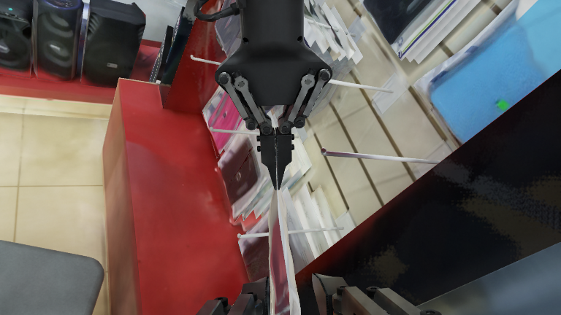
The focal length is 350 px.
Which is the more distant of the plastic packet near (281, 304) and the white hook near (437, 157)? the white hook
Which is the more distant of the point at (252, 36) and the black speaker near (104, 53)? the black speaker near (104, 53)
Which is the more distant of the point at (295, 30) and the point at (235, 120)? the point at (235, 120)
